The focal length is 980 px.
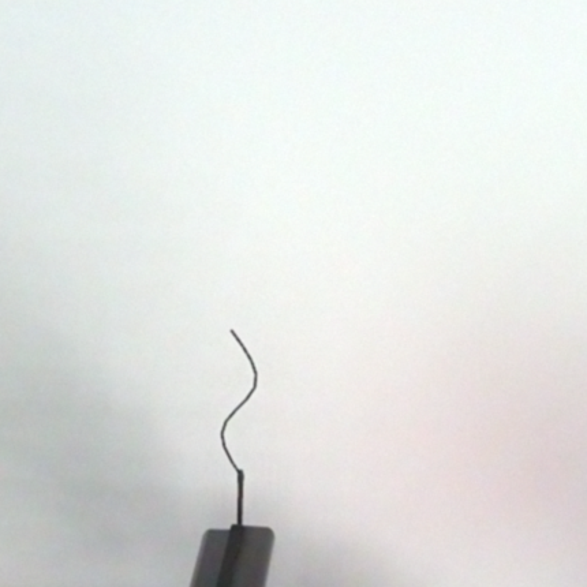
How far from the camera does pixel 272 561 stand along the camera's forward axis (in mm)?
152

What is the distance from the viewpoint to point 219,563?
14.5 centimetres

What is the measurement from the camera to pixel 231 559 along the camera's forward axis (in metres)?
0.14

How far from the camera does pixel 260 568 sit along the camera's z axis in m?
0.14

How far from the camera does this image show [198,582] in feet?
0.46

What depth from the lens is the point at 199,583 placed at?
13.9cm

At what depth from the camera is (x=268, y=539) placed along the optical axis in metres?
0.15

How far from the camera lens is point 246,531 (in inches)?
6.08

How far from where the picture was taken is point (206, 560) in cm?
14.6
